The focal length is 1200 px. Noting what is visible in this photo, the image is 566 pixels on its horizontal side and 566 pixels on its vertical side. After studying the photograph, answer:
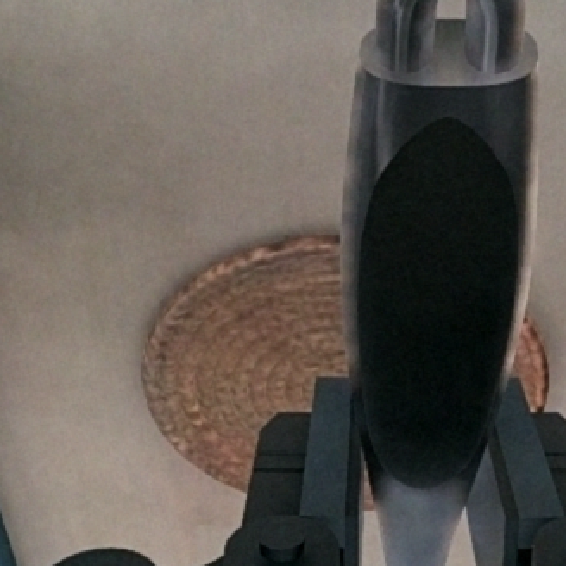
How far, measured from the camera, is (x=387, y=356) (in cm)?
11.8

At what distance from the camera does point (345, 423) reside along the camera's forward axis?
153 mm

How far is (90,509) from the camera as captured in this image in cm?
52.1

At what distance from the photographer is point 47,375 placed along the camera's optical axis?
0.461m

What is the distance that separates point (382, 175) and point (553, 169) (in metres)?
0.295

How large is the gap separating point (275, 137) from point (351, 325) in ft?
0.861

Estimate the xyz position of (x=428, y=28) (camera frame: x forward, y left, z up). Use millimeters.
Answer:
(86, -11, 19)

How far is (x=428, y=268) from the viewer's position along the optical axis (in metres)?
0.104

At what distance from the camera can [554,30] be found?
0.343 meters

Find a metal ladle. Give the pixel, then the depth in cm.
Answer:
(468,299), 10.8 cm

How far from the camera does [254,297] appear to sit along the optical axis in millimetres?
417

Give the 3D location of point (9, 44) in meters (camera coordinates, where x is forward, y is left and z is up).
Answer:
(0.357, 0.081, 0.071)

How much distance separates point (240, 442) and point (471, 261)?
378 millimetres

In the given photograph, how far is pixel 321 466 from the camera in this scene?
0.143 meters
